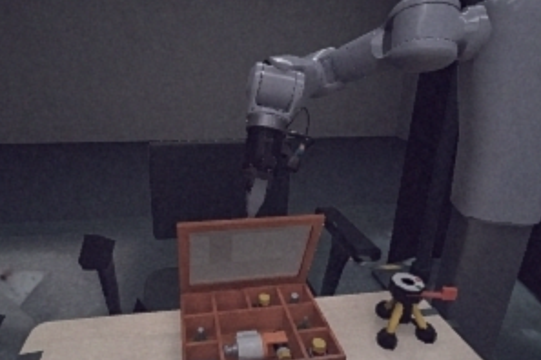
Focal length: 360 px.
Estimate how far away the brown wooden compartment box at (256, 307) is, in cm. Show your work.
Real size ≈ 26.8 cm
Edges: (180, 313), (316, 304)
Apparent size = sqrt((316 - 180)^2 + (313 - 304)^2) = 136 px
Distance = focal length * real size / apparent size = 360 * 26.8 / 136 = 70.9 cm
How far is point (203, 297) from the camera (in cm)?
70.9
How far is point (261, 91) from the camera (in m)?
0.648
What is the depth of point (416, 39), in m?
0.640
